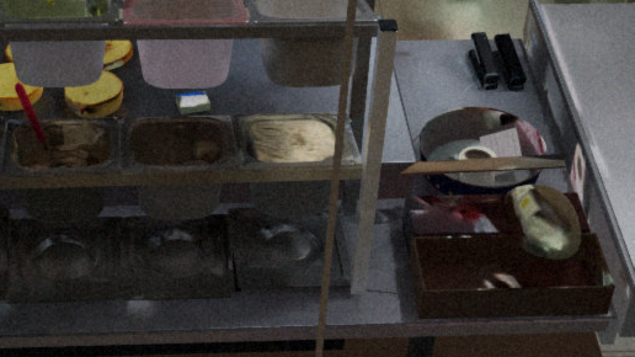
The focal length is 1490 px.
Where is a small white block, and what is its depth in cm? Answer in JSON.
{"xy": [196, 100], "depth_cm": 235.5}
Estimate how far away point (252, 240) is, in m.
2.24
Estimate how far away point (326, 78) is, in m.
1.93
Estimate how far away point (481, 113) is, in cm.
241.8
